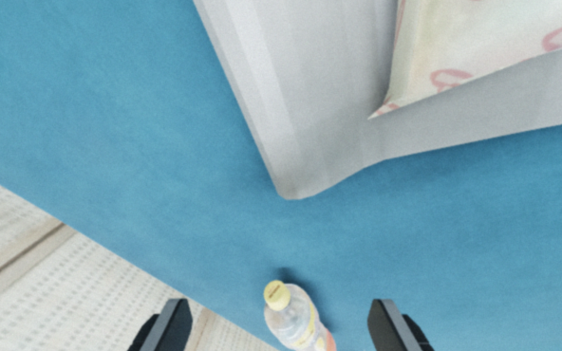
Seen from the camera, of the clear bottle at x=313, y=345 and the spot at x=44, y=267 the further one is the spot at x=44, y=267.
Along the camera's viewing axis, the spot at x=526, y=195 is 15.4 cm out.
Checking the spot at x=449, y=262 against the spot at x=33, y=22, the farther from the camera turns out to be the spot at x=449, y=262.
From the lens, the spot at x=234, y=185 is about 19.1 cm away.
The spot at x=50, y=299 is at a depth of 40.3 cm.
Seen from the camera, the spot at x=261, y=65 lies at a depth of 9.7 cm.
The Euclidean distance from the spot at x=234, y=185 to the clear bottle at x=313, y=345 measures 26.4 cm.
